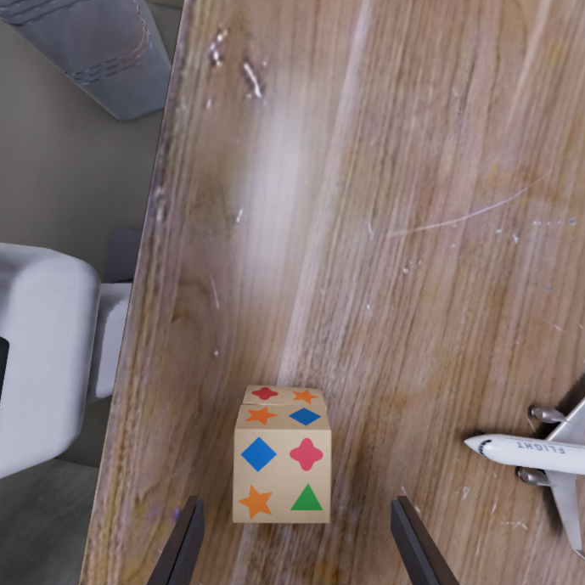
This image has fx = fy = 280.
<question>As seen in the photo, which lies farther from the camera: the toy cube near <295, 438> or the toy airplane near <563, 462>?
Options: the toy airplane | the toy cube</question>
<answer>the toy airplane</answer>
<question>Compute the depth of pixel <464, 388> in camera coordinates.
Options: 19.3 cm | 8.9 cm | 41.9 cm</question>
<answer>19.3 cm</answer>
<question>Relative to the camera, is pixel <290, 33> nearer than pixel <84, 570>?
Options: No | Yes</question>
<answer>Yes</answer>
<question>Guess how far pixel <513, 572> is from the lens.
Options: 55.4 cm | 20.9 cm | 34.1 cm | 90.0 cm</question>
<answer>20.9 cm</answer>
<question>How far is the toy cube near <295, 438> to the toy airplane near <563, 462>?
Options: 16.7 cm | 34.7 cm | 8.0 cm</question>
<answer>16.7 cm</answer>
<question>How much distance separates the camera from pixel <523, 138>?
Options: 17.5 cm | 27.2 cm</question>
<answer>17.5 cm</answer>
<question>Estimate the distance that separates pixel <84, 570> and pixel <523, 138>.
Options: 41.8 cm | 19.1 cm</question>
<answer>41.8 cm</answer>
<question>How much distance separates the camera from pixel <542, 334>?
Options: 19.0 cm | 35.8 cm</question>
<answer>19.0 cm</answer>
